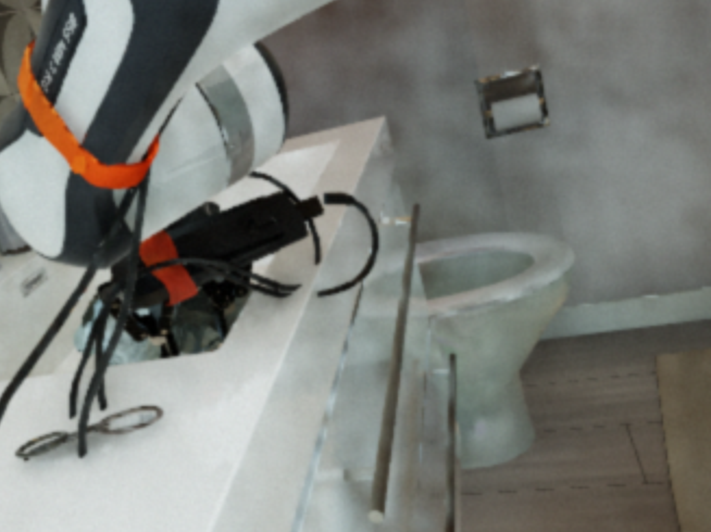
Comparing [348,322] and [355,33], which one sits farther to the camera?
[355,33]

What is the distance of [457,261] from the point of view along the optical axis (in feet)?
5.745

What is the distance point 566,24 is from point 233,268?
1.551 meters

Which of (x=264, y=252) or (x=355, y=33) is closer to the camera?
(x=264, y=252)

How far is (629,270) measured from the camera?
203.7 centimetres

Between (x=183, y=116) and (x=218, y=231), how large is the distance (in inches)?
5.40

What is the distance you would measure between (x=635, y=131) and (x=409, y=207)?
578 millimetres

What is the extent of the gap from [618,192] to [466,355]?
70.7 cm

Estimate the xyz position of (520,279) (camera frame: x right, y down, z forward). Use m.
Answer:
(0.318, 0.023, 1.505)

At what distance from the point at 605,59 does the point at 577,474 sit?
0.962 m

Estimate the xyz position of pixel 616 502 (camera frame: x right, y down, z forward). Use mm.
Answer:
(493, 455, 1517)

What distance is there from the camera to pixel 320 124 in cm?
197.4

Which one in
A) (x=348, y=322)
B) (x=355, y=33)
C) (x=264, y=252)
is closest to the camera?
(x=264, y=252)

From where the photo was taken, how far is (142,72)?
25.7cm

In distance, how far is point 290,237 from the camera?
521mm

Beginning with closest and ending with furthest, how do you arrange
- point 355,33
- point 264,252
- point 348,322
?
1. point 264,252
2. point 348,322
3. point 355,33

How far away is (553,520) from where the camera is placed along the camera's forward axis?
1.506m

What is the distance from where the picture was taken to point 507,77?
6.139 feet

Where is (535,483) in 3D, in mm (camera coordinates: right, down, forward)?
(366, 451, 1611)

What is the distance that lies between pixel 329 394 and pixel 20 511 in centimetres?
22.7

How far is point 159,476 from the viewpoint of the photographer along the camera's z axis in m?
0.347

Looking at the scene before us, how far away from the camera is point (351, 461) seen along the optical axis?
0.535m
